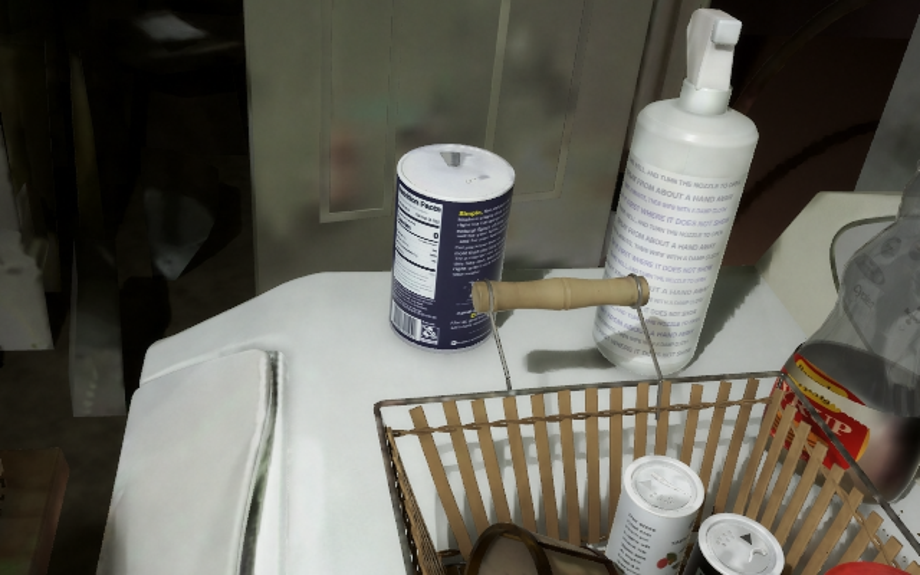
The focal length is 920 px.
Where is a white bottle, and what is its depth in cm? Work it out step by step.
Location: (707, 177)
Opposite edges: (615, 217), (724, 249)
Span in the image = sqrt((724 - 615)^2 + (249 - 217)^2) = 114 px
Actual span ≈ 8.0 cm
Distance from the camera = focal length * actual span / span in the image = 920 * 8.0 / 114 = 64.6 cm
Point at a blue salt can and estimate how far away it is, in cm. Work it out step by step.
Location: (442, 230)
Opposite edges: (445, 353), (457, 143)
Span in the image = sqrt((457 - 445)^2 + (353 - 143)^2) = 210 px
Actual span ≈ 15.9 cm
Distance from the camera = focal length * actual span / span in the image = 920 * 15.9 / 210 = 69.7 cm
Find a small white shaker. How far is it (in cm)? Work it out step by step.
Location: (661, 516)
Opposite edges: (616, 509), (692, 527)
Span in the image = sqrt((692 - 616)^2 + (527 - 509)^2) = 78 px
Actual span ≈ 4.0 cm
Distance from the camera = focal length * actual span / span in the image = 920 * 4.0 / 78 = 47.2 cm
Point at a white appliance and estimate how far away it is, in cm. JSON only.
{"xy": [190, 408], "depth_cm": 70.3}
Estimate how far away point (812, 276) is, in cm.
78.8
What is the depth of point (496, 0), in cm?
169.8
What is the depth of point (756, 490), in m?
0.556
